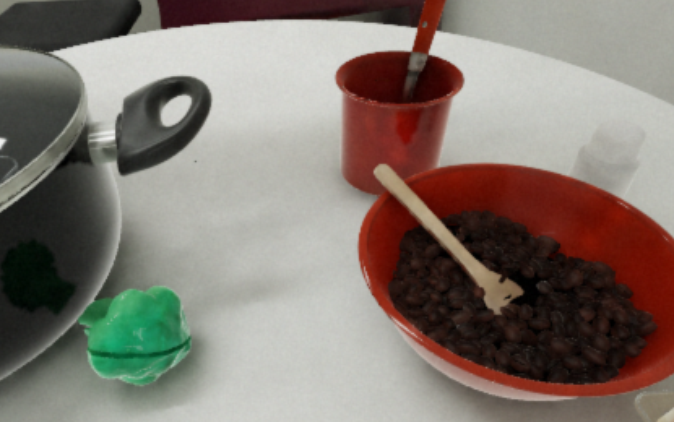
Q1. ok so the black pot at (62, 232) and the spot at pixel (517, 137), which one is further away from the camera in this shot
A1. The spot at pixel (517, 137)

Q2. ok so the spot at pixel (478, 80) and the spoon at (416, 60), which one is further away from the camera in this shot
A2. The spot at pixel (478, 80)

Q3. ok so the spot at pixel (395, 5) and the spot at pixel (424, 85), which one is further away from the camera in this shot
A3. The spot at pixel (395, 5)

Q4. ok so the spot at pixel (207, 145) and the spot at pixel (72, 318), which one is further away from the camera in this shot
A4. The spot at pixel (207, 145)

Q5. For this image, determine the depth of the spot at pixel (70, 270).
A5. Approx. 9.6 in

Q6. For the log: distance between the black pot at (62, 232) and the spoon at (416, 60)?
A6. Approx. 10.9 in

